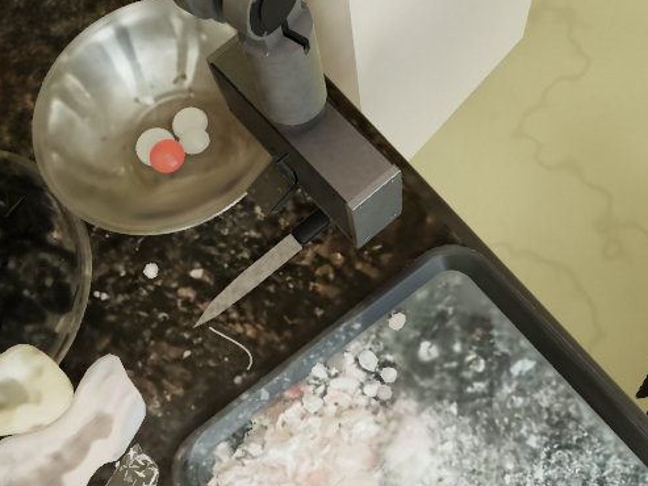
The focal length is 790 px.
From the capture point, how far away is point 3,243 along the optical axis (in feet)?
2.393

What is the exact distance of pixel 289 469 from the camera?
656 millimetres

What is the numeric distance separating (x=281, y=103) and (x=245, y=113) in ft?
0.336

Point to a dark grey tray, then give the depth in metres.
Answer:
[484,372], 0.672 metres

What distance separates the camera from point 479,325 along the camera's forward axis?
684mm

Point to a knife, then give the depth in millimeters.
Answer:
(234,292), 714 millimeters

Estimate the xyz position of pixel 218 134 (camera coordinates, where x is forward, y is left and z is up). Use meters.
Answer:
(0.766, 0.103, 0.106)

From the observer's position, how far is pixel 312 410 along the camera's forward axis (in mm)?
669

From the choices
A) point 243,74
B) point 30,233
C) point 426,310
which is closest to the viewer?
point 243,74

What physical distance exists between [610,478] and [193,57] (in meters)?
0.520

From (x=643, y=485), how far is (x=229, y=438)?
32.4 cm

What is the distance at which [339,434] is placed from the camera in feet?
2.175

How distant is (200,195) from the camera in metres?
0.725

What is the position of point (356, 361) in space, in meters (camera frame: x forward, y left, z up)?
(0.684, -0.027, -0.101)

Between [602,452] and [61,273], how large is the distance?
1.601 feet

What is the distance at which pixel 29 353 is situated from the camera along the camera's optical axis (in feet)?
2.139

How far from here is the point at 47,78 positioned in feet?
2.395

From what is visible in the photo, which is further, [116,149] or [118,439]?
[116,149]

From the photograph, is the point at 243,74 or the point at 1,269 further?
the point at 1,269
